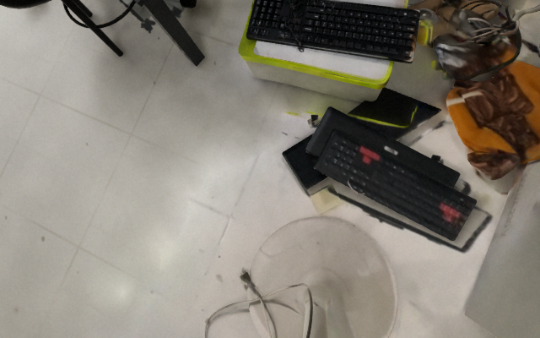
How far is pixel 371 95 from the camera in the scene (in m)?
0.807

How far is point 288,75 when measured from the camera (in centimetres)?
85.1

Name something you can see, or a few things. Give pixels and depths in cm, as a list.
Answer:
- upturned black keyboard (404, 155): 80.5 cm

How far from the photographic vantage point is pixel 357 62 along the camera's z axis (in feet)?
2.437

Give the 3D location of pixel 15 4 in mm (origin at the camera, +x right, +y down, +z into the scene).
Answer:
(-584, -377, 688)

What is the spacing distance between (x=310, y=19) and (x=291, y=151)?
0.351 m

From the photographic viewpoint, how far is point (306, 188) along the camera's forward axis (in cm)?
85.5

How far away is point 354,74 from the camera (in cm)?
73.9

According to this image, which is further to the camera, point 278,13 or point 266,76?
point 266,76

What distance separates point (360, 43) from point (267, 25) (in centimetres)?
24.4

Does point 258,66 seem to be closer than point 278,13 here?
No

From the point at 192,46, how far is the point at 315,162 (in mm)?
512

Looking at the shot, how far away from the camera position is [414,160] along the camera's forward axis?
802 millimetres

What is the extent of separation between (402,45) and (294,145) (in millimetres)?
371

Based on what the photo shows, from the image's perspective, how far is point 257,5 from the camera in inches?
31.51

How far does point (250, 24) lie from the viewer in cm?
79.8

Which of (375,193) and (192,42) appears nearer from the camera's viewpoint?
(375,193)

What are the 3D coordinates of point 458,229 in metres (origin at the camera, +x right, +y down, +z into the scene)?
(0.495, 0.158, 0.786)
